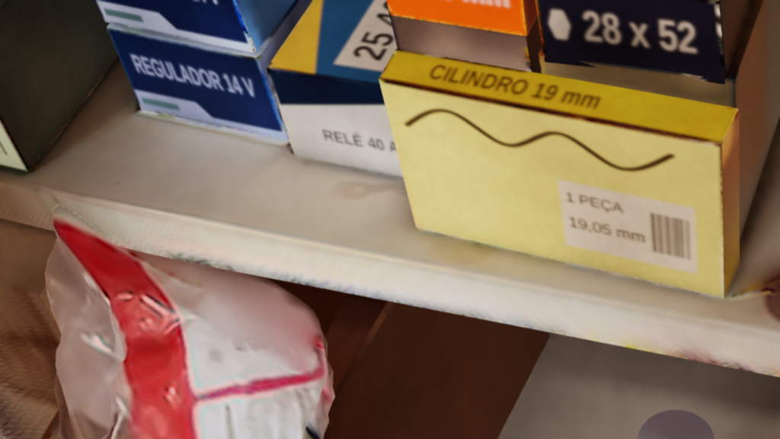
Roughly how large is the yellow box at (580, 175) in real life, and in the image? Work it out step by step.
Actual span ≈ 14.5 cm
Edge pixels: (394, 142), (739, 204)
Span in the image = sqrt((739 - 394)^2 + (204 - 142)^2) = 351 px
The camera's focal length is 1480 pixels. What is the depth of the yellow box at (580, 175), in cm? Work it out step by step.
Depth = focal length * actual span / span in the image = 1480 * 14.5 / 351 = 61.1 cm
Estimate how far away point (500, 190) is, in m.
0.62
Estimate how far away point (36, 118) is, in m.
0.73
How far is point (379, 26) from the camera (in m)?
0.68
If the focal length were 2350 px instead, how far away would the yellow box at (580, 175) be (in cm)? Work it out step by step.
Depth = focal length * actual span / span in the image = 2350 * 14.5 / 351 = 97.1 cm
